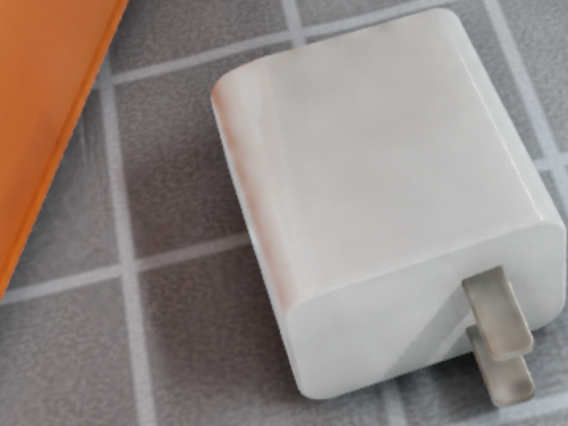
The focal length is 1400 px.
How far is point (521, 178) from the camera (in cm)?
21.2
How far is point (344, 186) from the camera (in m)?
0.215
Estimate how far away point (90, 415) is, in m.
0.228
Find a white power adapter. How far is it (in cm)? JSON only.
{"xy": [348, 127], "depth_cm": 22.2}
